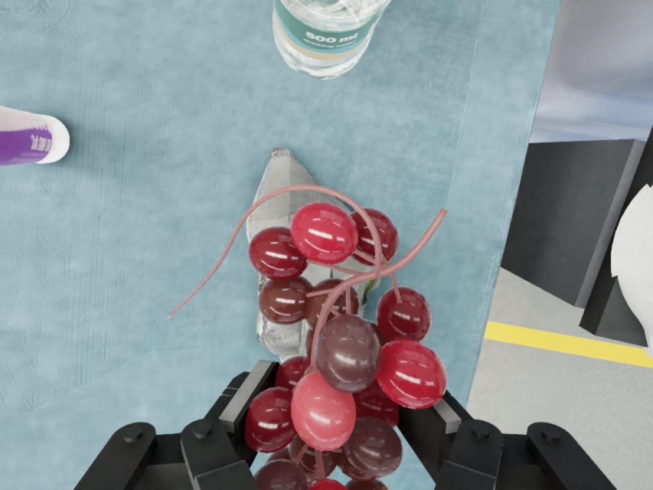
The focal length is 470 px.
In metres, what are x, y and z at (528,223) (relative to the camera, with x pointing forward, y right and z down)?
(0.490, 0.210, -0.022)

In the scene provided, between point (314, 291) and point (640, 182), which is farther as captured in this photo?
point (640, 182)

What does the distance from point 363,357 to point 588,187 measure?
1.204ft

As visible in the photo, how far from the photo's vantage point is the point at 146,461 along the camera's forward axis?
12.3cm

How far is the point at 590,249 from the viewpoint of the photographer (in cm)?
38.9

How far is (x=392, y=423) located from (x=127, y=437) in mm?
87

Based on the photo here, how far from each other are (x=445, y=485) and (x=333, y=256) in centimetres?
6.4

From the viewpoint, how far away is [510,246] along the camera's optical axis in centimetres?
51.5

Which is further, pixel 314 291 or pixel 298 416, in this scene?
pixel 314 291

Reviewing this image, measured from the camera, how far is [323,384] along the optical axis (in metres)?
0.13

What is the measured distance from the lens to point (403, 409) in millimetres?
161

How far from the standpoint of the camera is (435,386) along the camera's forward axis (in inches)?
5.29

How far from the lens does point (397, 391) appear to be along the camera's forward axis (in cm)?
13.5

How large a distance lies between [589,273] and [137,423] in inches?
14.63

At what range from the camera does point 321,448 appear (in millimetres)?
133

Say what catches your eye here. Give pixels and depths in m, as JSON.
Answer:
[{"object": "grapes", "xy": [346, 360], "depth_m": 0.124}]

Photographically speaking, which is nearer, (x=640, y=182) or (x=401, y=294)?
(x=401, y=294)

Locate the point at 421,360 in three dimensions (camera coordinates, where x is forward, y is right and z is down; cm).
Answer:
(13.5, 2.7, 3.3)
